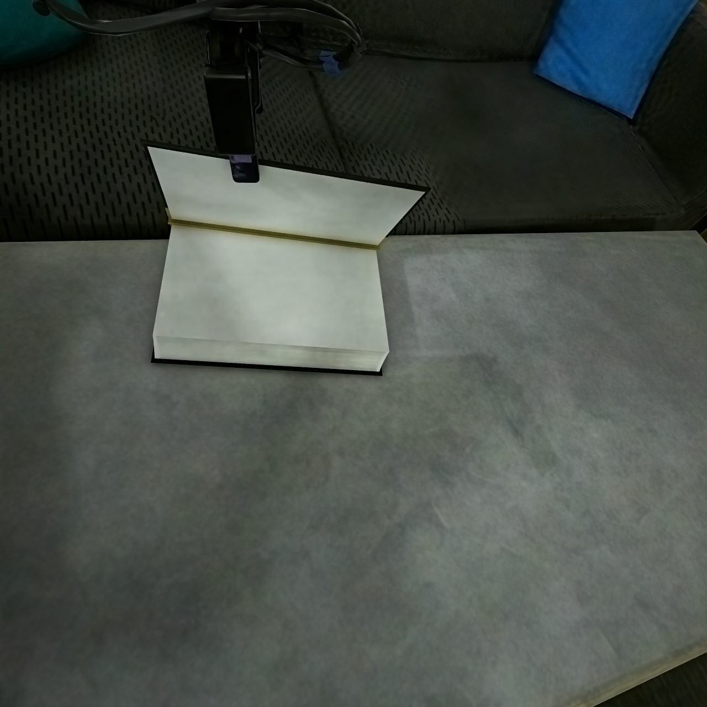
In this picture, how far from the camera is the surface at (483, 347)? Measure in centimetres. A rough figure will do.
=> 58
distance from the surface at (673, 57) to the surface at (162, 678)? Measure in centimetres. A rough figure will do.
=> 140
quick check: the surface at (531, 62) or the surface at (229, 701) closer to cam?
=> surface at (229, 701)
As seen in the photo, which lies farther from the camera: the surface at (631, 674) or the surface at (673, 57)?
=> surface at (673, 57)
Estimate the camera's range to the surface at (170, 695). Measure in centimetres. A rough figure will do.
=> 33
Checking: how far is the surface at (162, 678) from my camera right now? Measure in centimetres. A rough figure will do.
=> 34
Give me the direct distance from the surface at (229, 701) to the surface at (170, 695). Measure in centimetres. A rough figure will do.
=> 4
